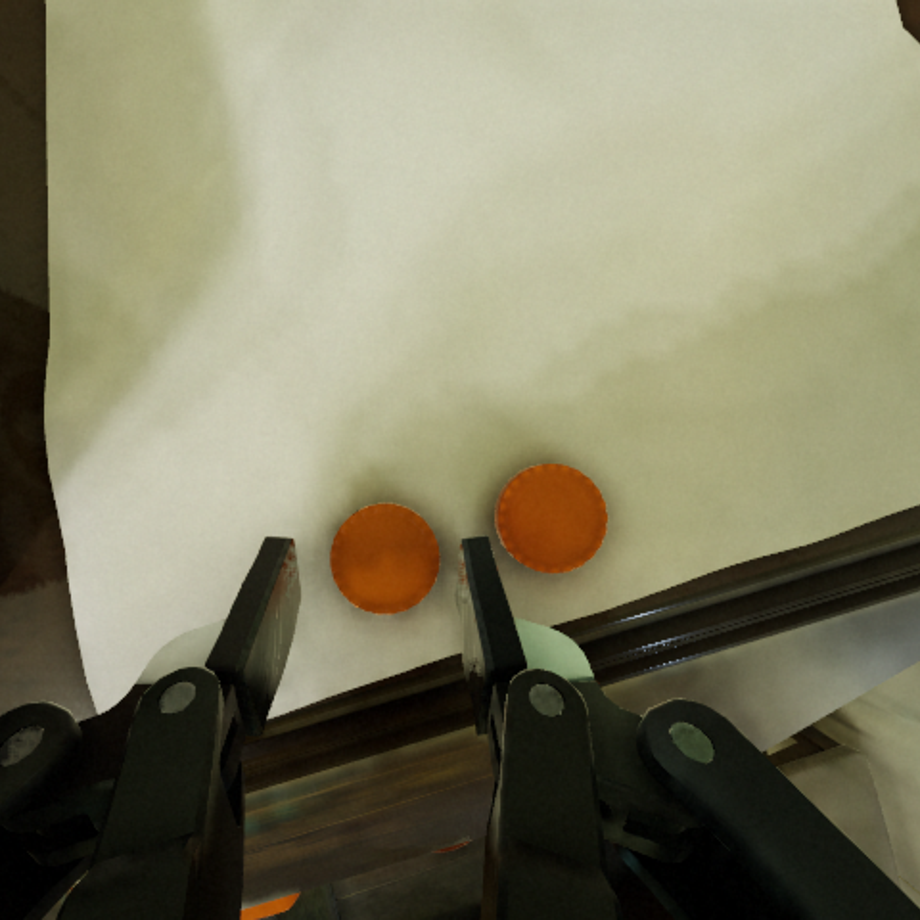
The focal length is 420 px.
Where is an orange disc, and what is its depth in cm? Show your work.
Pixel: (380, 577)
Edge pixels: (346, 598), (425, 519)
Size in the image = √((425 - 346)² + (598 - 519)²) = 112 px
Real size ≈ 3.2 cm
Distance = focal length × real size / size in the image = 420 × 3.2 / 112 = 12.0 cm
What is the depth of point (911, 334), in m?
0.130
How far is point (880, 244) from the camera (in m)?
0.132
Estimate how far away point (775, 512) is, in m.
0.128
